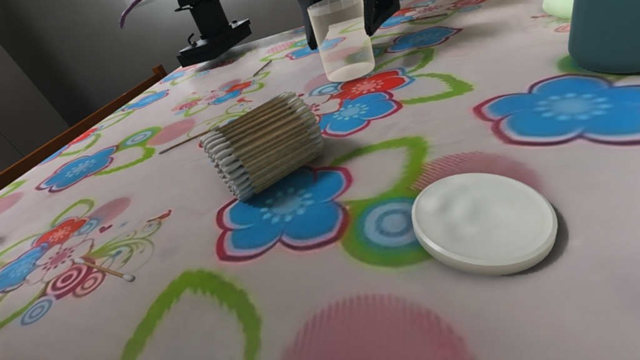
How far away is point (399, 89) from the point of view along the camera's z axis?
0.272m

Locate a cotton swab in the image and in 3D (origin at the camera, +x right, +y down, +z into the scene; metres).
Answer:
(79,260), at (-0.155, 0.052, 0.199)

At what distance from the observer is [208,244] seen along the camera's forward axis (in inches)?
6.99

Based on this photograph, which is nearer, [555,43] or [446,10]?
[555,43]

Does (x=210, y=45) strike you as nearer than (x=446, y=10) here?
No

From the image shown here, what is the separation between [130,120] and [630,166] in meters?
0.540

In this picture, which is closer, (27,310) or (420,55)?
(27,310)

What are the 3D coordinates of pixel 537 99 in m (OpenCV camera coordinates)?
(0.139, -0.052, 0.197)

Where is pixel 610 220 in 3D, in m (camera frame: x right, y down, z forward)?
(0.112, 0.016, 0.119)

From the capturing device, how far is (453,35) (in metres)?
0.343

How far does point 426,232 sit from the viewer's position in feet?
0.430

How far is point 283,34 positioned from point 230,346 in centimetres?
68.0

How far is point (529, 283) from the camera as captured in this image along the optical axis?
0.359 feet

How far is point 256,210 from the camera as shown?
0.190 m

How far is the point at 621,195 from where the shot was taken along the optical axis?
0.126 meters

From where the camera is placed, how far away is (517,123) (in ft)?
0.601

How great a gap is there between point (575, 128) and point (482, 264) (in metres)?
0.110

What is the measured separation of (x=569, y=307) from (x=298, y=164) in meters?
0.153
